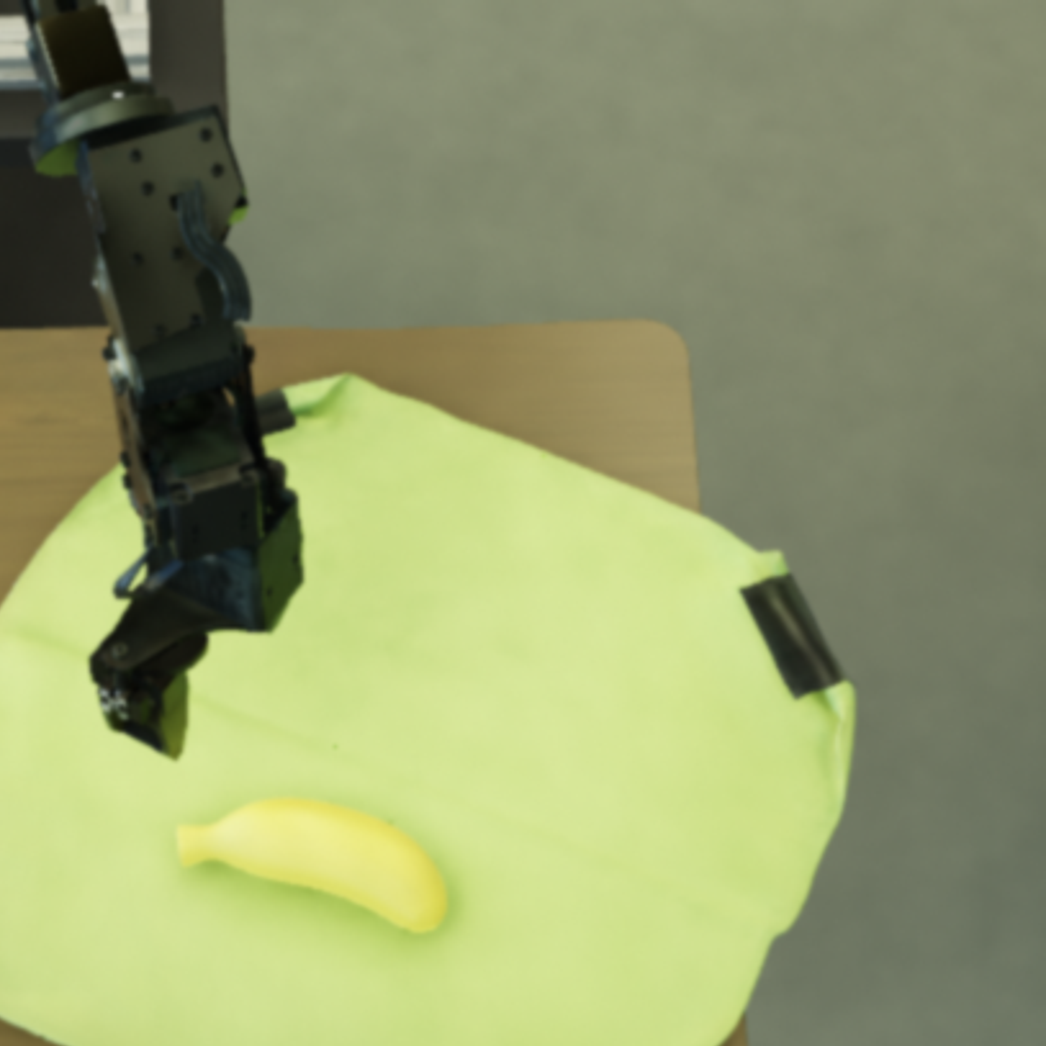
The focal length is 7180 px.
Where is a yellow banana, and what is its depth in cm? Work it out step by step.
Pixel: (389, 854)
Edge pixels: (216, 822), (444, 887)
Apparent size = √((444 - 216)² + (887 - 822)²) = 237 px
Physical size ≈ 8.2 cm
Depth = focal length · physical size / apparent size = 7180 · 8.2 / 237 = 248.4 cm
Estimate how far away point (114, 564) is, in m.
2.56
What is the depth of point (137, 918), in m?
2.48
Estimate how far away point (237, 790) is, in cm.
250.9
